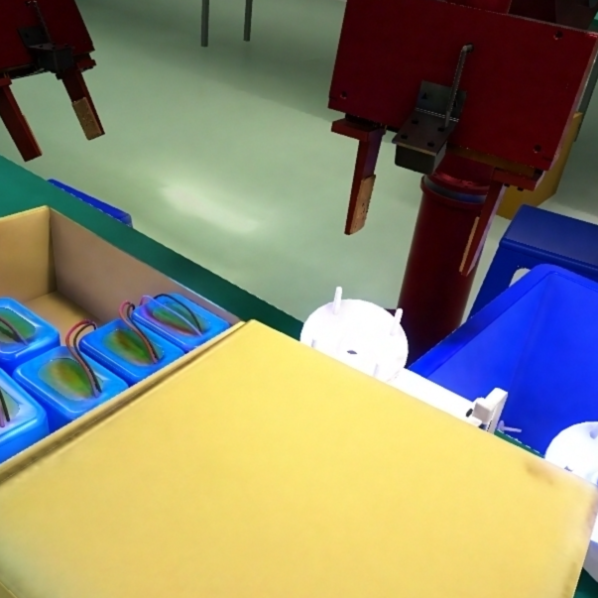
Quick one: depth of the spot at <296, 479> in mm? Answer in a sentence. In this image, the depth of the spot at <296, 479> is roughly 296 mm.
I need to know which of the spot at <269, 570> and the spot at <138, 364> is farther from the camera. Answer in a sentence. From the camera's viewpoint, the farther of the spot at <269, 570> and the spot at <138, 364> is the spot at <138, 364>.
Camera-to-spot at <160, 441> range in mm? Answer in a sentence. The camera is separated from the spot at <160, 441> by 306 mm.
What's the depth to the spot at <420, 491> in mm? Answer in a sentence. The picture puts the spot at <420, 491> at a depth of 297 mm.
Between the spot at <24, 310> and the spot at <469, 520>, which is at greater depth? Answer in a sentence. Between the spot at <24, 310> and the spot at <469, 520>, the more distant from the lens is the spot at <24, 310>.
